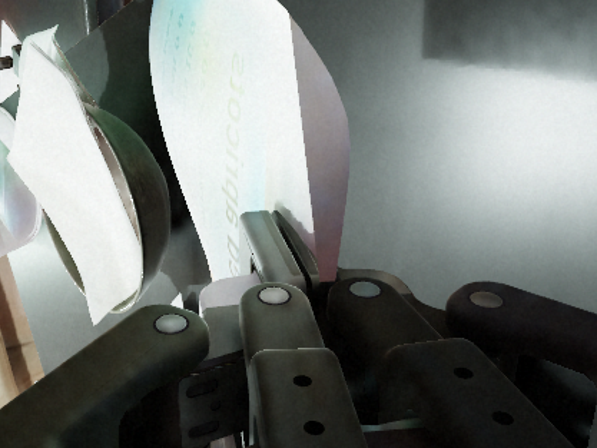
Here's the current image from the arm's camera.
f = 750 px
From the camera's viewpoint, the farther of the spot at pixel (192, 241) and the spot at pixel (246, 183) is the spot at pixel (192, 241).
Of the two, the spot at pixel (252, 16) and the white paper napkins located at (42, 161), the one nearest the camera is the spot at pixel (252, 16).
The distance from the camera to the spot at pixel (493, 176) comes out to 14 in.
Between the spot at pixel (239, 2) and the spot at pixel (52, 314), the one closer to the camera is the spot at pixel (239, 2).
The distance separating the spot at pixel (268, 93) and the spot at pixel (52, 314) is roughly 29 in.
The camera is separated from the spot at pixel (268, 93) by 6 in.
